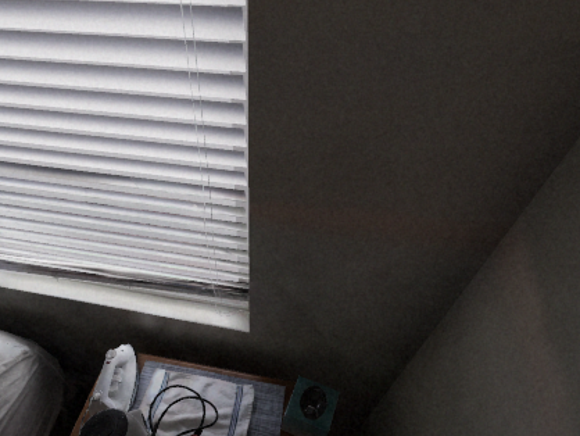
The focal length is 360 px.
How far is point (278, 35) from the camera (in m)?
0.474
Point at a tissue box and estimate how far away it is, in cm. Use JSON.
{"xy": [318, 408], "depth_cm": 91.7}
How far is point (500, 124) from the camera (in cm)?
49.7
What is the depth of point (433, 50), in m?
0.450
